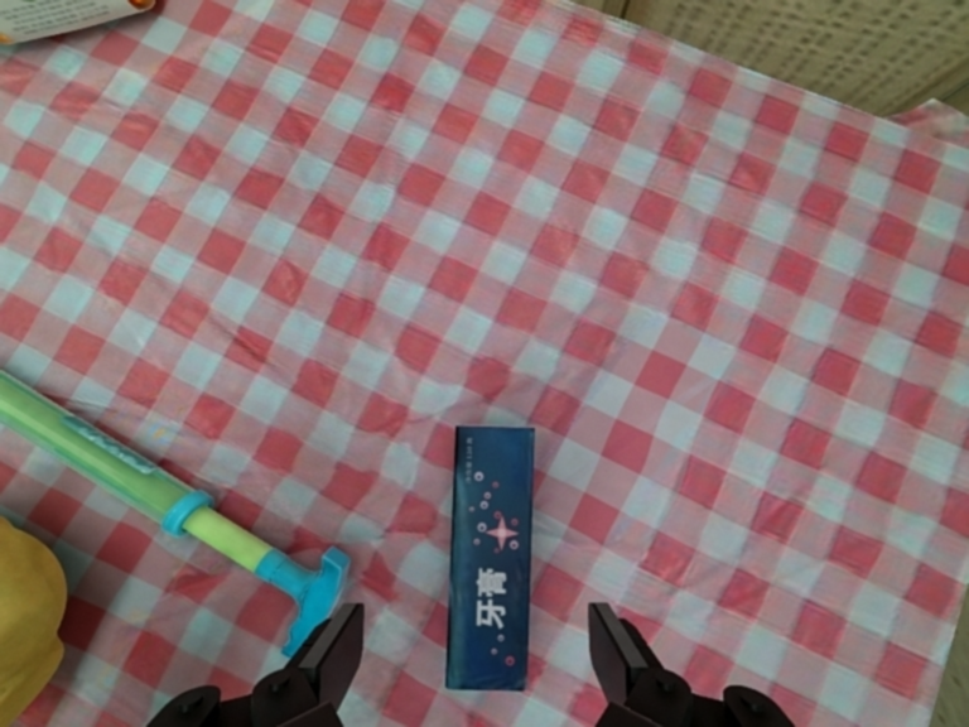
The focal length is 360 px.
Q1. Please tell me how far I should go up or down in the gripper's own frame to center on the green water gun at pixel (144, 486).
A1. Up 2.9 centimetres

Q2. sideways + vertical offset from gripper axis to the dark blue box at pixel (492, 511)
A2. Right 0.8 centimetres, then up 1.6 centimetres

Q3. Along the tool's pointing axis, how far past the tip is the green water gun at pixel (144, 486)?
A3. 10.4 centimetres

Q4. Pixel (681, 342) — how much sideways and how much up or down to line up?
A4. Right 15.9 centimetres, then up 13.4 centimetres

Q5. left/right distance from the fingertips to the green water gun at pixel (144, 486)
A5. Left 23.2 centimetres

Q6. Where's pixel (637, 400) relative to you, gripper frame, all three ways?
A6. Right 12.2 centimetres, then up 8.8 centimetres, then forward 12.8 centimetres

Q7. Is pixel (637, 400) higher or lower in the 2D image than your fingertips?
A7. Higher

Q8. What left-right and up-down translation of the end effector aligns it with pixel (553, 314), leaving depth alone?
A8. Right 5.8 centimetres, then up 15.6 centimetres

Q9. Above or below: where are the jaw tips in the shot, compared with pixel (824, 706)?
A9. Above

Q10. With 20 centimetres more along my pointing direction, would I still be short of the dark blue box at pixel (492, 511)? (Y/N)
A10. N

